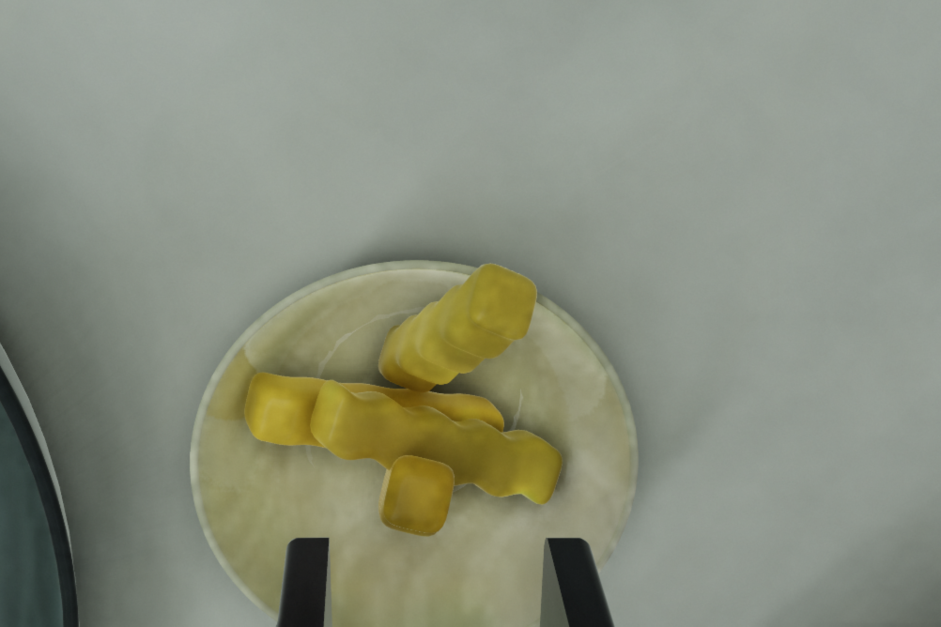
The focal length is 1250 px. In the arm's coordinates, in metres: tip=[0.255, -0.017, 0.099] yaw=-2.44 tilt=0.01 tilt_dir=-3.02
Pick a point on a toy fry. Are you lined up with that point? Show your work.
Toy fry: at (415, 481)
Spot straight below the gripper: (430, 503)
Gap right in the picture ≈ -0.002 m
Gap up in the picture ≈ 0.003 m
Picture right, in the arm's axes = (cos(yaw), sin(yaw)) = (cos(-2.44), sin(-2.44)) = (-0.764, -0.645)
Picture up, in the arm's axes = (-sin(yaw), cos(yaw)) = (0.645, -0.764)
Move = gap right × picture right + gap up × picture up = -0.002 × (-0.764, -0.645) + 0.003 × (0.645, -0.764) = (0.003, -0.001) m
Target = tip + move = (0.255, -0.017) + (0.003, -0.001) = (0.258, -0.018) m
Length of the move = √(0.003² + (-0.001)²) = 0.003 m
Lined up (within 0.02 m)? 0.003 < 0.02, so yes
